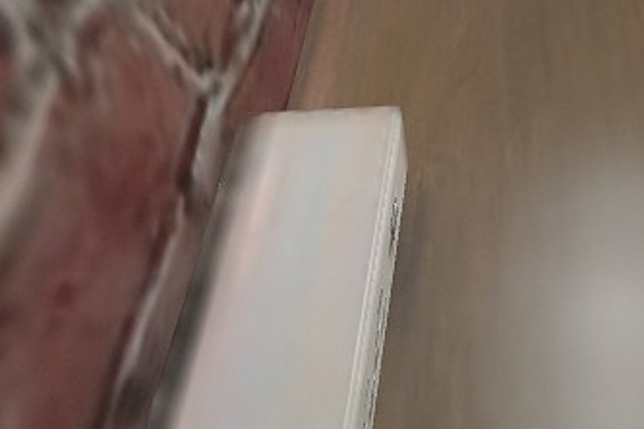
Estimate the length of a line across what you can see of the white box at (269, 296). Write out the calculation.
True span ≈ 7.5 cm
Edge pixels: (187, 285), (386, 312)
Span in the image = √((386 - 187)² + (312 - 285)²) = 201 px
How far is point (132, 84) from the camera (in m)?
0.121
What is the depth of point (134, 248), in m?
0.120
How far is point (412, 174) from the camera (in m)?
0.173
